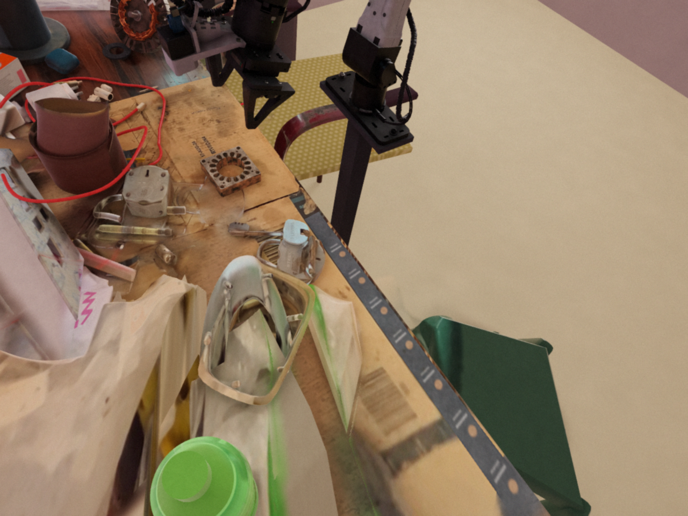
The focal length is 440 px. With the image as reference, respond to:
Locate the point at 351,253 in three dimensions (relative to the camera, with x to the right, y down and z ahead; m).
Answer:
(0.012, -0.006, 0.683)

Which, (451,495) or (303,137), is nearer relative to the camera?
(451,495)

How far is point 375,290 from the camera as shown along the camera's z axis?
0.654m

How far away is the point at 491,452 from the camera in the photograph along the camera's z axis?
0.550 m

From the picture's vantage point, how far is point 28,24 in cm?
80.2

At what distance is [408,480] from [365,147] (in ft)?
2.071

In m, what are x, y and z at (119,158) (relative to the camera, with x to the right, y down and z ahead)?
(-0.347, -0.153, 0.685)

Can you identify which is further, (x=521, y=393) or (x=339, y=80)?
(x=521, y=393)

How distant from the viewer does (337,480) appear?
51.1cm

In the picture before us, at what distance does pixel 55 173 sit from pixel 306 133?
0.705 m

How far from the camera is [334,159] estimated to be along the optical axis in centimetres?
119.3

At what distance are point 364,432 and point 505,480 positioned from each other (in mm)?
178

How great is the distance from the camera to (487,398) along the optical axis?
937 millimetres

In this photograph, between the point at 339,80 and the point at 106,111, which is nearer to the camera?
the point at 106,111

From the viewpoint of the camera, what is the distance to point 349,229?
1.161m

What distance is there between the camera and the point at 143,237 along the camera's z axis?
652mm

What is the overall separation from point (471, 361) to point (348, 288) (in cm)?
46.6

